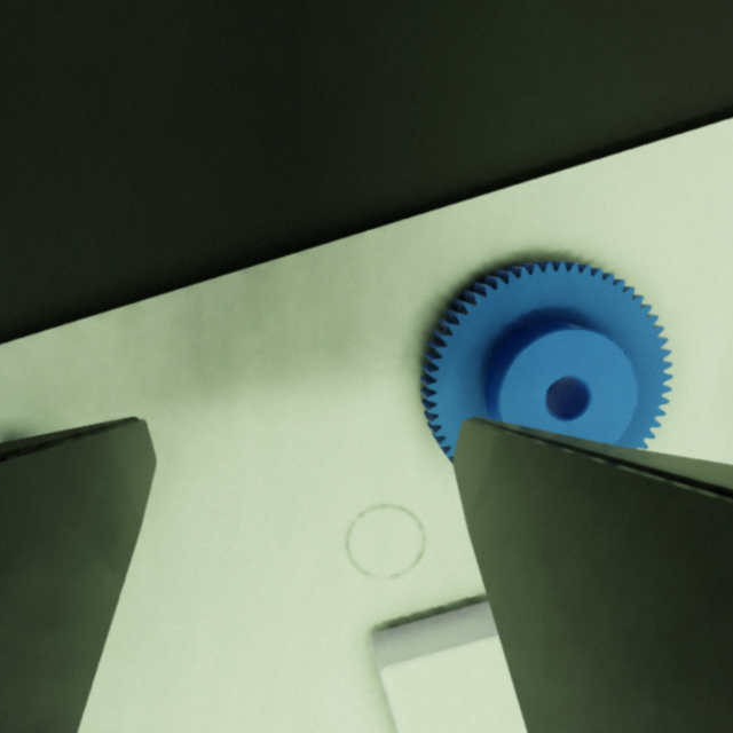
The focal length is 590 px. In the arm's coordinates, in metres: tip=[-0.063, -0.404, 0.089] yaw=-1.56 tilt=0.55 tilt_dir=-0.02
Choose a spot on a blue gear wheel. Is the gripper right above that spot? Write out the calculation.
Blue gear wheel: at (546, 321)
Where the gripper would land: (302, 373)
Gap right in the picture ≈ 0.060 m
Gap up in the picture ≈ 0.015 m
Picture right, in the arm's axes = (cos(yaw), sin(yaw)) = (cos(-1.56), sin(-1.56)) = (0.011, -1.000)
Picture up, in the arm's axes = (-sin(yaw), cos(yaw)) = (1.000, 0.011)
Move = gap right × picture right + gap up × picture up = 0.060 × (0.011, -1.000) + 0.015 × (1.000, 0.011) = (0.016, -0.060) m
Target = tip + move = (-0.063, -0.404) + (0.016, -0.060) = (-0.047, -0.464) m
Length of the move = √(0.016² + (-0.060)²) = 0.062 m
Lined up (within 0.02 m)? 0.062 ≥ 0.02, so no
